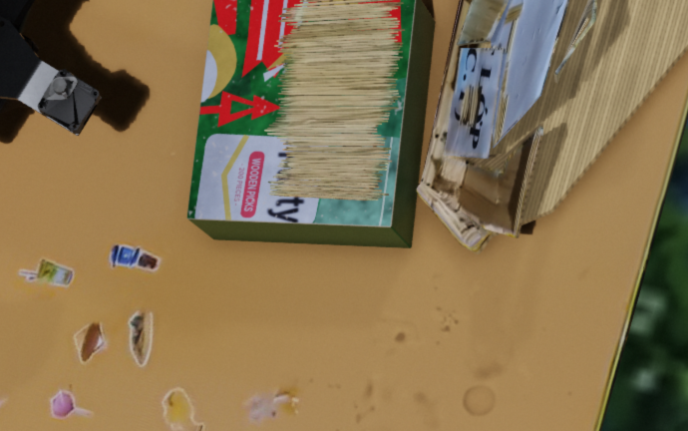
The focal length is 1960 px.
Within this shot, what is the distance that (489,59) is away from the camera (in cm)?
104.5

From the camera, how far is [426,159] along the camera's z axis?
1.093 metres

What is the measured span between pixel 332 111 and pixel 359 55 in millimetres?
35

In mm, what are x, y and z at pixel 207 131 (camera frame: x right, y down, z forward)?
(-76, -47, 1099)

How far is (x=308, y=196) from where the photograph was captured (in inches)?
41.99

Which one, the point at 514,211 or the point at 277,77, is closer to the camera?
the point at 514,211

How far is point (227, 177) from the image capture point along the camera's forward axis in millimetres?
1086

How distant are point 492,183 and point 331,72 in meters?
0.111

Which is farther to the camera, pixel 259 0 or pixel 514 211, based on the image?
pixel 259 0

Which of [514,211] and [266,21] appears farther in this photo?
[266,21]

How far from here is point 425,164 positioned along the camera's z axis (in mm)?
1093

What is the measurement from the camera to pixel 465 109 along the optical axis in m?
1.066

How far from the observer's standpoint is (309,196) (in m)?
1.066

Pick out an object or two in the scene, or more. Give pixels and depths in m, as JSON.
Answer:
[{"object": "tan irregular slab", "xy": [503, 100], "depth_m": 1.028}]

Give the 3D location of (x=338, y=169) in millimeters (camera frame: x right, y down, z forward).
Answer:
(-3, -25, 1066)

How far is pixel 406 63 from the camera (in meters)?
1.074

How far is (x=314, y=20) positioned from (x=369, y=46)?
3.8cm

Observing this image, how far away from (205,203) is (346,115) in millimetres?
92
